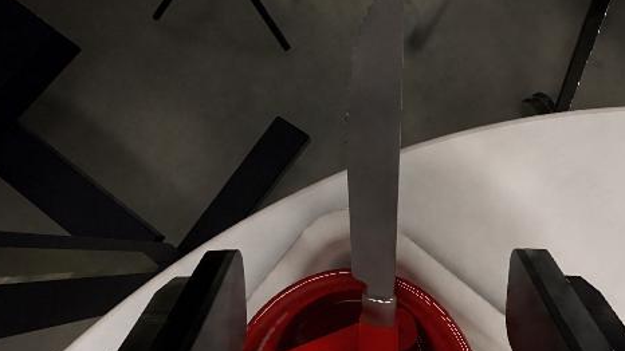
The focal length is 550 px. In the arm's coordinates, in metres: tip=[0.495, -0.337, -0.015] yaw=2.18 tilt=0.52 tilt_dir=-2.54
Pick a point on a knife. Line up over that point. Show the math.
Knife: at (370, 73)
Where the gripper would land: (373, 274)
Offset right in the image ≈ -0.001 m
Offset up in the image ≈ 0.053 m
Image right, in the arm's axes = (cos(yaw), sin(yaw)) = (cos(2.18), sin(2.18)) = (-0.572, 0.820)
Image up, in the arm's axes = (-sin(yaw), cos(yaw)) = (-0.820, -0.572)
Move = offset right × image right + offset up × image up = -0.001 × (-0.572, 0.820) + 0.053 × (-0.820, -0.572) = (-0.043, -0.031) m
New position = tip + move = (0.495, -0.337) + (-0.043, -0.031) = (0.452, -0.368) m
Distance to move = √((-0.043)² + (-0.031)²) = 0.053 m
Lined up already (within 0.02 m)? 0.053 ≥ 0.02, so no
